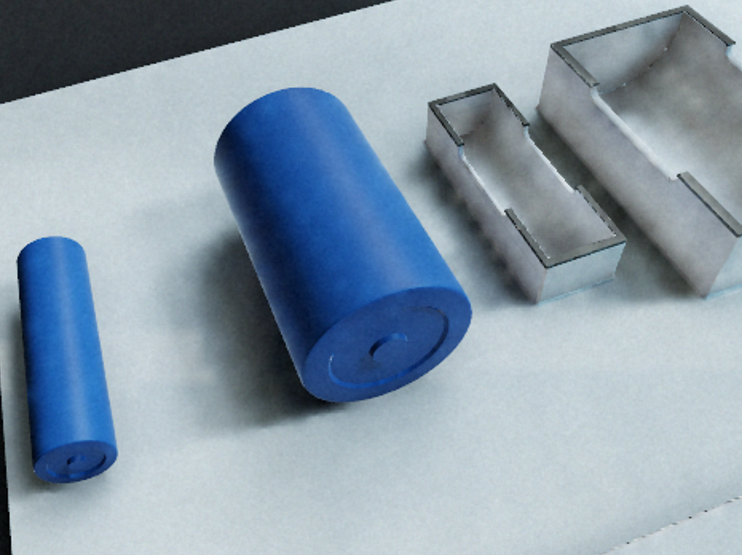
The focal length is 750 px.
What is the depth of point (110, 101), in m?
0.21
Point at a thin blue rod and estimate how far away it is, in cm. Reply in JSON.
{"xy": [63, 375], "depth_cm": 13.8}
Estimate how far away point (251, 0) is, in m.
0.26
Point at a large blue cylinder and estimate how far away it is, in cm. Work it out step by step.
Location: (272, 161)
Endpoints: (239, 111), (412, 382)
Apparent size = √((412 - 239)² + (382 - 111)²) = 322 px
Actual size ≈ 6.5 cm
Distance = focal length × actual size / apparent size = 750 × 6.5 / 322 = 15.1 cm
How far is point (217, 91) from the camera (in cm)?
21.3
